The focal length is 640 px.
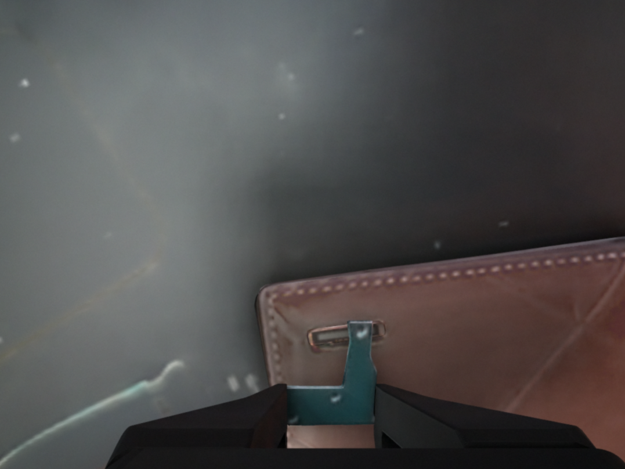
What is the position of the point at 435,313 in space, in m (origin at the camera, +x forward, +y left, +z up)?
(0.183, -0.035, -0.022)

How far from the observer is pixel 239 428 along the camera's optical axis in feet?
0.301

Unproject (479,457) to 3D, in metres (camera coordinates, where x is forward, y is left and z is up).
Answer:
(0.086, -0.022, -0.029)

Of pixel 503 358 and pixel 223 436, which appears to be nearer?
pixel 223 436

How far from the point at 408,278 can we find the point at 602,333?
0.187 feet

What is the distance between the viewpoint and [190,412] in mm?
107

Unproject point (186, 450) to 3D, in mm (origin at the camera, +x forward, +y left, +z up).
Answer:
(86, 17, -29)

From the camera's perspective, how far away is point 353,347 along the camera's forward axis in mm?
160

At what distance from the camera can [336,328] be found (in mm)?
182

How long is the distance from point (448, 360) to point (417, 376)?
10 millimetres

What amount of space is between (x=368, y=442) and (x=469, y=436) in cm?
10.7

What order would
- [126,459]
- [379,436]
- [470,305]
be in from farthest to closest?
1. [470,305]
2. [379,436]
3. [126,459]

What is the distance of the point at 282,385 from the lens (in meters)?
0.157

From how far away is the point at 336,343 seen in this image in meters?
0.183

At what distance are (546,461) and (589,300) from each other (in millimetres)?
109

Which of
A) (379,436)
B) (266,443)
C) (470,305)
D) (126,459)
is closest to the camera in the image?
(126,459)

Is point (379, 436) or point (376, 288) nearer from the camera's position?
point (379, 436)

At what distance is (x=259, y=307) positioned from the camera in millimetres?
186

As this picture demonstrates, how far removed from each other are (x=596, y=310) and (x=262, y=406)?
0.111 metres

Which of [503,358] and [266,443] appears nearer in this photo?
[266,443]

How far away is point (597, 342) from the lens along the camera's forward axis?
18.5 centimetres

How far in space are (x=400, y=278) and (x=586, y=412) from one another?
6.8cm

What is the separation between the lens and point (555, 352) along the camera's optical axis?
18.5 cm
